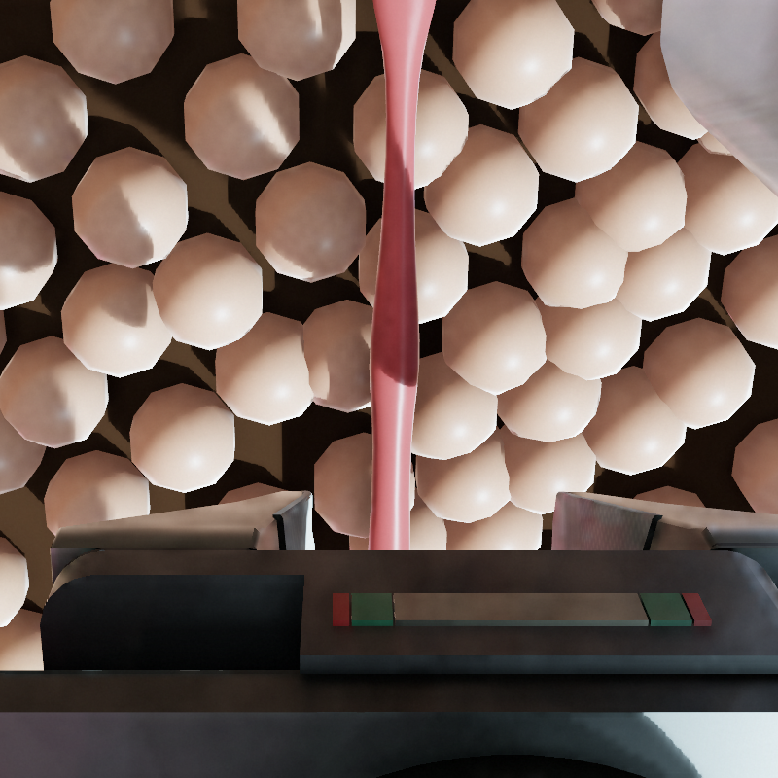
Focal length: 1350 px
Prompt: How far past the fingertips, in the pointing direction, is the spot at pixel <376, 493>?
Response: 2.4 cm.

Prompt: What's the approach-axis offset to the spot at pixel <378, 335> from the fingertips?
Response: I'd say 1.9 cm.

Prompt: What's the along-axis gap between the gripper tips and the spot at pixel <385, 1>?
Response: Estimated 1.1 cm.

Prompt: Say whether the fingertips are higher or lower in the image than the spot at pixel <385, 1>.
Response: In the image, the fingertips appear lower than the spot at pixel <385, 1>.

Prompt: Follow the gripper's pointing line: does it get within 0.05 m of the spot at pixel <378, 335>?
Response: yes

